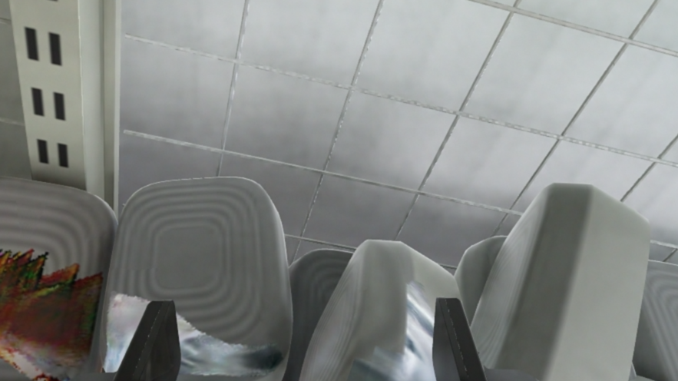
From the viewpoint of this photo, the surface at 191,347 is 10.5 in away.
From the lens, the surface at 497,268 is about 12.5 in away.
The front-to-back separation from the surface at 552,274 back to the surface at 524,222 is 2.1 in.
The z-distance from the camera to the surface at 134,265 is 11.8 in.
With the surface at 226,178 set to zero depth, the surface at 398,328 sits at -5.0 in.
